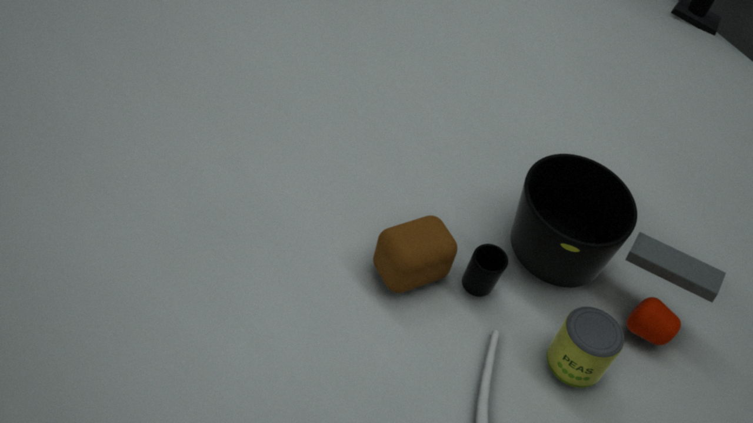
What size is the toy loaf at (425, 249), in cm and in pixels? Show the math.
Physical span ≈ 6.9 cm
Edge pixels: (375, 267), (454, 239)
Span in the image = √((454 − 375)² + (267 − 239)²) = 84 px
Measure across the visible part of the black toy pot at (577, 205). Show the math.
Physical span ≈ 11.2 cm
Edge pixels: (526, 269), (607, 168)
Span in the image = √((607 − 526)² + (269 − 168)²) = 129 px
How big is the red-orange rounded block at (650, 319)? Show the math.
Physical span ≈ 3.8 cm
Edge pixels: (636, 306), (671, 339)
Span in the image = √((671 − 636)² + (339 − 306)²) = 48 px
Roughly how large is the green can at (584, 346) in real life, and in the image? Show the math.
Physical span ≈ 6.5 cm
Edge pixels: (561, 381), (607, 313)
Span in the image = √((607 − 561)² + (381 − 313)²) = 82 px
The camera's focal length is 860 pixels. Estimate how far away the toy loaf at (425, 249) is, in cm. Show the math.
Distance = focal length × physical span / span in the image = 860 × 6.9 / 84 = 70.6 cm
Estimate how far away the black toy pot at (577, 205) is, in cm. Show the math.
Distance = focal length × physical span / span in the image = 860 × 11.2 / 129 = 74.7 cm
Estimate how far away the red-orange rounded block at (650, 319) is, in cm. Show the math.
Distance = focal length × physical span / span in the image = 860 × 3.8 / 48 = 68.1 cm
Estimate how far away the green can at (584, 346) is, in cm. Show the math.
Distance = focal length × physical span / span in the image = 860 × 6.5 / 82 = 68.2 cm
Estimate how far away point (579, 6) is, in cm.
100.5
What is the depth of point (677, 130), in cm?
89.2
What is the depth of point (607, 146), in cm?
86.0
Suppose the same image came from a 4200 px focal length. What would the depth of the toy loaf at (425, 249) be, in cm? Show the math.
Distance = focal length × physical span / span in the image = 4200 × 6.9 / 84 = 345.0 cm
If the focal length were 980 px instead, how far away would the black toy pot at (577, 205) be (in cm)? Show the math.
Distance = focal length × physical span / span in the image = 980 × 11.2 / 129 = 85.1 cm
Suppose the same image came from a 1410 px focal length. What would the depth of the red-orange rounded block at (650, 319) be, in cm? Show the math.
Distance = focal length × physical span / span in the image = 1410 × 3.8 / 48 = 111.6 cm
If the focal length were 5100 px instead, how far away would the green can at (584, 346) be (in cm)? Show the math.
Distance = focal length × physical span / span in the image = 5100 × 6.5 / 82 = 404.3 cm
